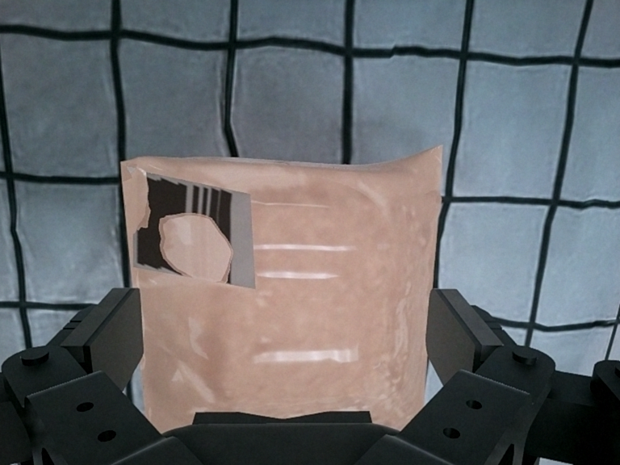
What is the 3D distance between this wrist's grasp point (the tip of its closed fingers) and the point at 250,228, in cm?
3.3

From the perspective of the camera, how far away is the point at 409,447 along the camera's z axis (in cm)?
6.6

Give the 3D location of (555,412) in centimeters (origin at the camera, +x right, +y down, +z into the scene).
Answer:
(4.9, 3.6, 9.9)

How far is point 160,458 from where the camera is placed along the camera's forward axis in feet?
0.207

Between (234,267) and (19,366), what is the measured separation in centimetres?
5.5

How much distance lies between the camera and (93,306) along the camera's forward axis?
0.137m

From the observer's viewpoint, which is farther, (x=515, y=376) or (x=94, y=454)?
(x=515, y=376)

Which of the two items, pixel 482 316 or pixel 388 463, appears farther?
pixel 482 316

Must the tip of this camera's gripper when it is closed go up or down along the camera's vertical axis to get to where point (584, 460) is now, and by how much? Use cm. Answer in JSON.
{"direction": "down", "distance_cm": 2.2}

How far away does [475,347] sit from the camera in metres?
0.111

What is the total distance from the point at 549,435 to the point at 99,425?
0.279ft

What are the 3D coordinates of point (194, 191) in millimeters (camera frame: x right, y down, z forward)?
(-32, -11, 136)

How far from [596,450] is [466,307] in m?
0.043

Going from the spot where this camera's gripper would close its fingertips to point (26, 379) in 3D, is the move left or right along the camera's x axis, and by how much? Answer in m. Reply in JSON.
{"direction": "left", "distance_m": 0.046}

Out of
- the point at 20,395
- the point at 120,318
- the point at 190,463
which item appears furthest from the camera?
the point at 120,318

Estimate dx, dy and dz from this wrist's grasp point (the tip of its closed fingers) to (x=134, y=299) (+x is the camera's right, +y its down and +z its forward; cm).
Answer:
(-4.2, -0.5, -1.5)

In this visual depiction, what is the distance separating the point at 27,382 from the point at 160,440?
1.52 inches

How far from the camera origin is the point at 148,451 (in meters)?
0.064

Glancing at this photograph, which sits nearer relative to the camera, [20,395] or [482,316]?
[20,395]

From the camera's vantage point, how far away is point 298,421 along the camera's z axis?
0.280ft

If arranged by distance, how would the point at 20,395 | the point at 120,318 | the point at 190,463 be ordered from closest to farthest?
the point at 190,463 → the point at 20,395 → the point at 120,318

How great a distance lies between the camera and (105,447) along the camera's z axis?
68 mm

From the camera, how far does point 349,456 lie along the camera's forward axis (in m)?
0.076

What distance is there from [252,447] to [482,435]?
0.114 ft

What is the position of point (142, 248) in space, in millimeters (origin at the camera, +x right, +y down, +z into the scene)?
(-47, 4, 139)

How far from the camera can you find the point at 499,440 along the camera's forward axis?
0.071m
